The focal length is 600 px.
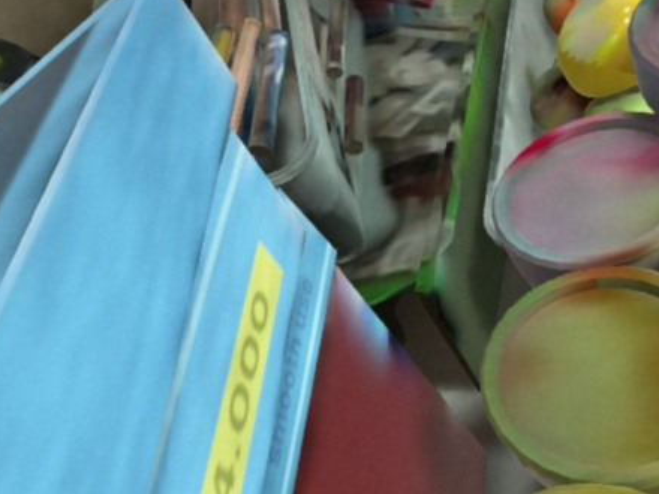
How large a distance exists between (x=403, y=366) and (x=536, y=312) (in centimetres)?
11.8

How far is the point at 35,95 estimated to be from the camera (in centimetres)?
9.4

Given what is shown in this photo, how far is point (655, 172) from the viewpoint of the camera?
0.118 meters

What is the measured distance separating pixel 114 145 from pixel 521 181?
3.49 inches

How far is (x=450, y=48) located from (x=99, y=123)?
0.307 m

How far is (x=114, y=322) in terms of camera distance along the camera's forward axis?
71 mm

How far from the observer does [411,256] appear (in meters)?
0.280

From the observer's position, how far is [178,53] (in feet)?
0.332

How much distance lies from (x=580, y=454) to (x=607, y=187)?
0.175 ft

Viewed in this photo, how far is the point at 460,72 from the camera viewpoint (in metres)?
0.347

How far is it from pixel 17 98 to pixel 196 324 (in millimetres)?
50

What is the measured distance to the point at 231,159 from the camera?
0.346 ft

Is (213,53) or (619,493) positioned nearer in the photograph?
(619,493)

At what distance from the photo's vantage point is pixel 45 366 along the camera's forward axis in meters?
0.061

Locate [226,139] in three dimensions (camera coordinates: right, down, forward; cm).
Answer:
(-1.8, -1.9, 10.6)

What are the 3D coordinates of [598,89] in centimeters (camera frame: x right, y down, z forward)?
(12.8, -7.5, 29.6)

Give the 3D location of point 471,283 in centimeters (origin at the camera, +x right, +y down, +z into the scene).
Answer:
(7.1, 1.9, 30.6)

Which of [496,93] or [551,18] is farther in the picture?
[551,18]

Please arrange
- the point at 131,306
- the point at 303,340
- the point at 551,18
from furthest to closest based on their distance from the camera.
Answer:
1. the point at 551,18
2. the point at 303,340
3. the point at 131,306

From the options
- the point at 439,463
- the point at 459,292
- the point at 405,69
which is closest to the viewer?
the point at 439,463

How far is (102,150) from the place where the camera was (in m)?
0.078
